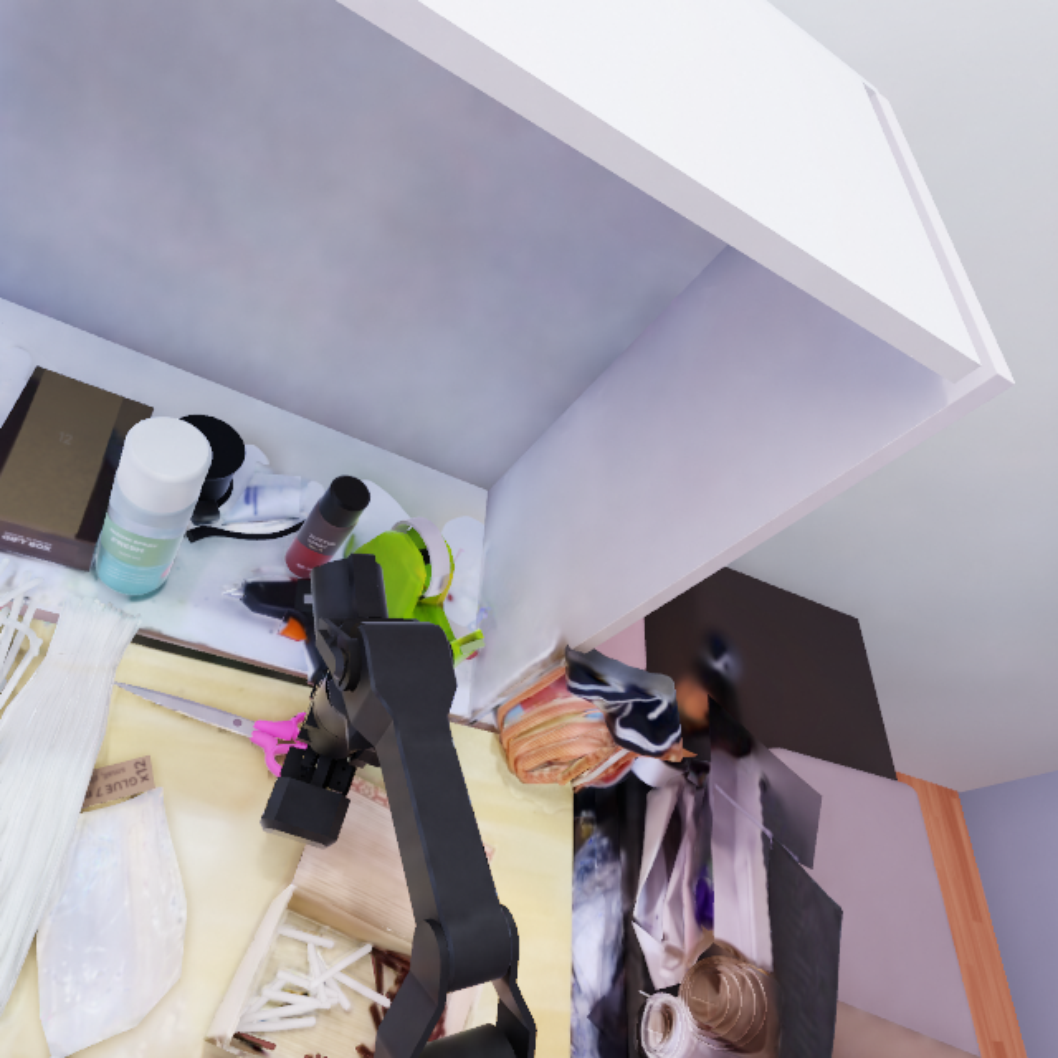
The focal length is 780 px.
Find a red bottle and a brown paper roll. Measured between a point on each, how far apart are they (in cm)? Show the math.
Red bottle: at (349, 506), depth ≈ 71.9 cm
Brown paper roll: at (723, 1012), depth ≈ 67.3 cm
Offset in the image plane ≈ 55.2 cm
Depth offset = 71.9 - 67.3 = 4.6 cm
Distance = √(offset in the image plane² + depth offset²) = √(55.2² + 4.6²) = 55.4 cm
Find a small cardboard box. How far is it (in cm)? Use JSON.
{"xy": [328, 893], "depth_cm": 66.0}
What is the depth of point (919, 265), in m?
0.441
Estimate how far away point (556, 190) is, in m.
0.674
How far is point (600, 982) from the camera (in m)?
0.817
